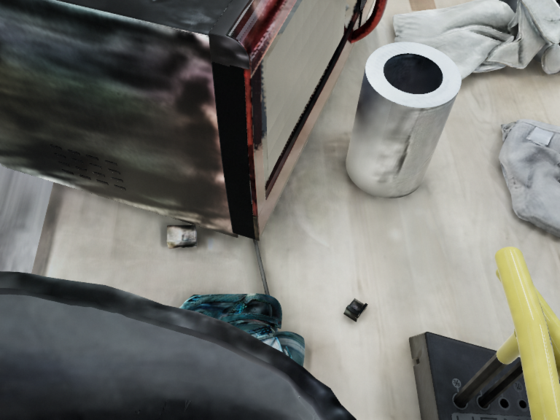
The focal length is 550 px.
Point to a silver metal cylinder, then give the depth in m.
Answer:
(394, 109), 0.557 m

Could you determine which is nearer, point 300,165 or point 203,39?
point 203,39

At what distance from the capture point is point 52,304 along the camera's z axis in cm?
26.6

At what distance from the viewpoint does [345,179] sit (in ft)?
2.257

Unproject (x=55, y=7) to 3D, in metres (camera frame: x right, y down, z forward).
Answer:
(-0.170, -0.153, 0.417)

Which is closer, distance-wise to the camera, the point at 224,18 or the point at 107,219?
the point at 224,18

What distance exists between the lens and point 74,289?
0.845 ft

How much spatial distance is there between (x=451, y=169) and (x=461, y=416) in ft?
1.066

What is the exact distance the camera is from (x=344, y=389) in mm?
540

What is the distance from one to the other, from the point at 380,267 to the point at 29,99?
1.317ft

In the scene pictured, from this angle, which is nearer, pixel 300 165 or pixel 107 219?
pixel 107 219

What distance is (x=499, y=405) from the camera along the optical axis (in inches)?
19.65

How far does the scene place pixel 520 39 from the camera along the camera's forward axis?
0.777 meters

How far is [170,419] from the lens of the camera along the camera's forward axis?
399mm

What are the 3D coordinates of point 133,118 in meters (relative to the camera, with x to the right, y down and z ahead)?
(-0.131, -0.082, 0.495)

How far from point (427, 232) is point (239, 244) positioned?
0.723 feet

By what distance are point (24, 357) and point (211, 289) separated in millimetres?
281

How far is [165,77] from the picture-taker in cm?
43.7
